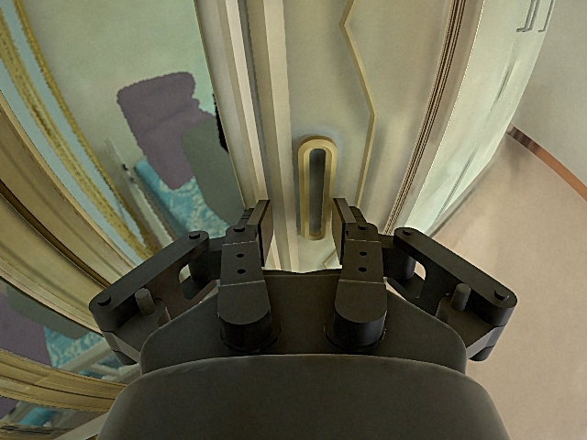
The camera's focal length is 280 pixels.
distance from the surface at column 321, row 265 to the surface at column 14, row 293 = 336mm
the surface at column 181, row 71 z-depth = 82mm
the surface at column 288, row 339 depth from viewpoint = 60mm
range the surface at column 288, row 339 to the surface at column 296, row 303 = 13mm
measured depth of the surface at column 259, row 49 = 86mm
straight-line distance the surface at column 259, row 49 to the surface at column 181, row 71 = 29mm
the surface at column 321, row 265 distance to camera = 229mm
